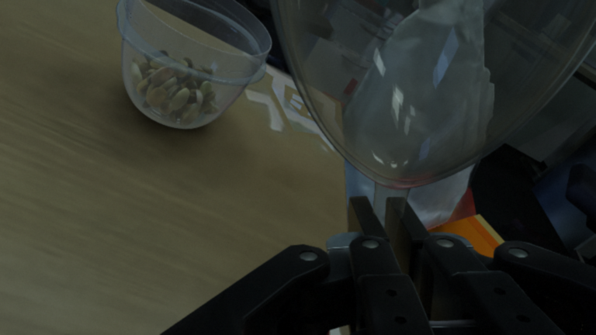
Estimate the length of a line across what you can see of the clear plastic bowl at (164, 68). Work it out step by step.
Actual size: about 8.5 cm
Edge pixels: (121, 64), (266, 64)
Size in pixels = 266 - 121 = 145 px
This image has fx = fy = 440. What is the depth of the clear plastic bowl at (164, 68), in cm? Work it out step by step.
Depth = focal length * actual size / size in pixels = 440 * 8.5 / 145 = 25.8 cm
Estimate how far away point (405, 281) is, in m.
0.097
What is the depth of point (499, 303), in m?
0.090
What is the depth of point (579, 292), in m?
0.104
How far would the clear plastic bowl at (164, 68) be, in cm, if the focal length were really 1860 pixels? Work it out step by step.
Depth = focal length * actual size / size in pixels = 1860 * 8.5 / 145 = 109.0 cm
